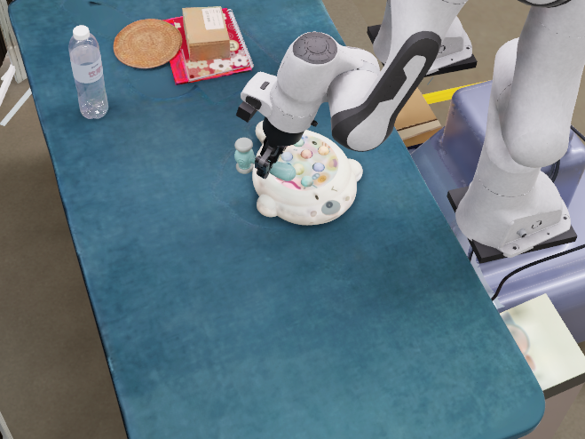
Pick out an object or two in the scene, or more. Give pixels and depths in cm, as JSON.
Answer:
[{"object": "clear water bottle", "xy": [90, 94], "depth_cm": 195.6}, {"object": "brown cardboard box", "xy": [209, 46], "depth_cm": 209.0}, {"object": "mint green toy hammer", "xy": [246, 167], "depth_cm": 181.9}, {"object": "round brown woven coaster", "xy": [160, 49], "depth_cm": 213.8}, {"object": "red spiral notebook", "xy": [225, 67], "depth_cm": 210.8}]

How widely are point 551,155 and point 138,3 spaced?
44.49 inches

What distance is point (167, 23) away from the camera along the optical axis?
218.7 cm

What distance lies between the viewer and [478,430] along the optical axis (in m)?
1.619

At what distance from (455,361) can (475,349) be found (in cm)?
4.5

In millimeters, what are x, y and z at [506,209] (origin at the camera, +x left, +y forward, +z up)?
(-395, 1759, 19)

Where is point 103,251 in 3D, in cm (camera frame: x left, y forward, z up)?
(36.0, 181.6, -6.0)

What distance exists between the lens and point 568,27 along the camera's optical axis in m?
1.409

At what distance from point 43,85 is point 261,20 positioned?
520 mm

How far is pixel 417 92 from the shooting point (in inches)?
100.14

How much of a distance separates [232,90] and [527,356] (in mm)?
856

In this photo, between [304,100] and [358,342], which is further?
[358,342]

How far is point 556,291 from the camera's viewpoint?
2198 millimetres

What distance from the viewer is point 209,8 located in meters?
2.144

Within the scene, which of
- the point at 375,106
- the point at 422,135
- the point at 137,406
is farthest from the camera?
the point at 422,135

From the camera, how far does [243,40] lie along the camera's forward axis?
2.161 m

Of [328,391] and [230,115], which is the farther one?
[230,115]

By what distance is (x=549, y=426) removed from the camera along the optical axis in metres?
2.262
